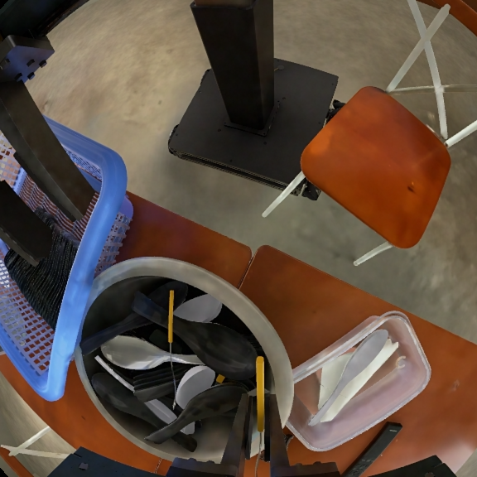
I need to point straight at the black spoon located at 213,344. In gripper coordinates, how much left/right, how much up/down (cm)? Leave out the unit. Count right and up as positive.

-4.8, 1.3

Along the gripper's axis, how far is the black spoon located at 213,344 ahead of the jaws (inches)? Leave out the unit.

3.4

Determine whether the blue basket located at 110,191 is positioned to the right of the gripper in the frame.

No.

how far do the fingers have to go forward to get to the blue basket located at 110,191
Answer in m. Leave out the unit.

0.042

